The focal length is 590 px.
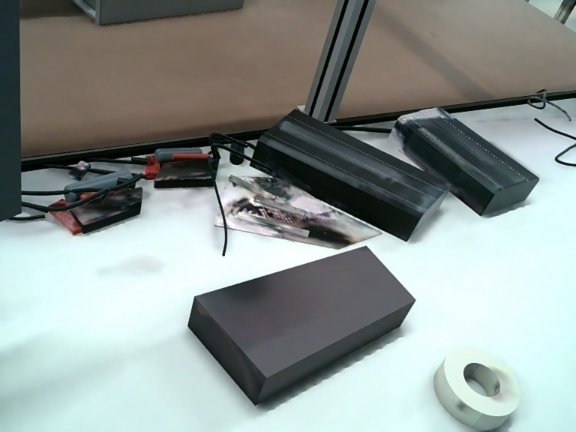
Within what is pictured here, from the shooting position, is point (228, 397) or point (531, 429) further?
point (531, 429)

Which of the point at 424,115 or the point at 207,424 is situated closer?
the point at 207,424

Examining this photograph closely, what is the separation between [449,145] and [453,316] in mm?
343

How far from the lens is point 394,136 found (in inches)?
41.24

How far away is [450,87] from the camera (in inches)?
50.17

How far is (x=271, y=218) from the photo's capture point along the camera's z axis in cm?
82.1

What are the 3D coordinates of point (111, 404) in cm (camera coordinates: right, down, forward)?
(-16.9, 18.0, 56.7)

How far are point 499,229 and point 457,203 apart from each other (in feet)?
0.256

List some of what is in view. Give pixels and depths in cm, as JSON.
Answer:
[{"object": "long dark box", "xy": [302, 301], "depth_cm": 65.7}, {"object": "tape roll", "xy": [484, 374], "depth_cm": 68.9}]

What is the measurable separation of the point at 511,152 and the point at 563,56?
0.638 m

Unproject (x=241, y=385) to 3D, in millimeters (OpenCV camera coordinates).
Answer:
(-48, 174, 610)

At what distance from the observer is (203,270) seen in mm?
723

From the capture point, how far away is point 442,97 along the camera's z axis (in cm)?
122.9

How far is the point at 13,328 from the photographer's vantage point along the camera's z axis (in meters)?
0.600

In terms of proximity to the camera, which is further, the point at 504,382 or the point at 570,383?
the point at 570,383

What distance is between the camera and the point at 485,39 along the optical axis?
155.5 cm

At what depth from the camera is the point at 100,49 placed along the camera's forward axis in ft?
3.360

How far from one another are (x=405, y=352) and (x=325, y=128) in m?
0.387
